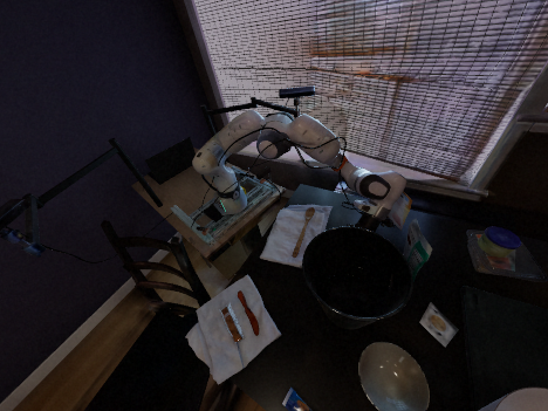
Q: Give the 3D distance separating the small bowl seen at (385, 372) and the white cloth seen at (228, 361). [millimeters] Reply in plain English.
A: Around 474 millimetres.
Q: Which one is closer to the lens, the small bowl seen at (385, 372) or the black chair seen at (166, 383), in this image? Reply in plain English.
A: The closer one is the small bowl.
Q: When you look at this picture and think about how far things are from the camera, which would you say is nearer, the point at (512, 165) or the black bin seen at (329, 267)? Reply in plain English.
A: The black bin seen at (329, 267), by the look of it.
Q: Find the distance between the white cloth seen at (228, 361) and the camera. [millimeters] Reply in plain English.
A: About 685 millimetres from the camera.
Q: Does the gap between the lens and the point at (43, 255) exceed 900 millimetres? True or false?
A: true
Q: Measure the straight-line distance from the black chair seen at (166, 383) to the black bin seen at (329, 267). [millimeters] Reply in plain English.
A: ~895 millimetres
